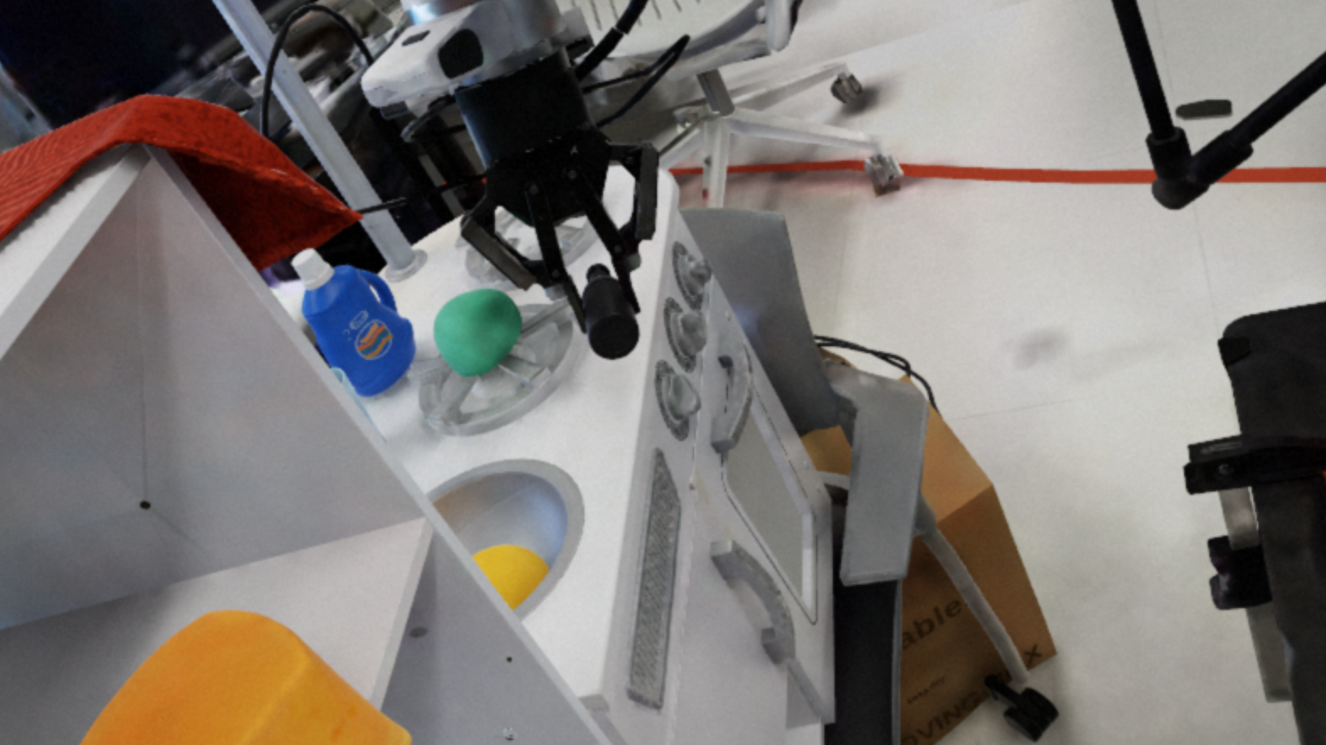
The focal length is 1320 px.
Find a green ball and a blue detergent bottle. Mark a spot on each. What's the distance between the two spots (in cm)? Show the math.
Green ball: pixel (477, 337), depth ≈ 93.3 cm
Blue detergent bottle: pixel (382, 350), depth ≈ 102.4 cm
Gap in the image plane ≈ 8.3 cm
Depth gap = 102.4 − 93.3 = 9.1 cm
Straight-line distance = √(gap in the image plane² + depth gap²) = √(8.3² + 9.1²) = 12.3 cm
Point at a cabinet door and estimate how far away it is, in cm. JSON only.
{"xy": [747, 712], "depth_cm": 90.2}
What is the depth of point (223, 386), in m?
0.582
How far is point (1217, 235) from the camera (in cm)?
205.7
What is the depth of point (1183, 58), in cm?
246.4
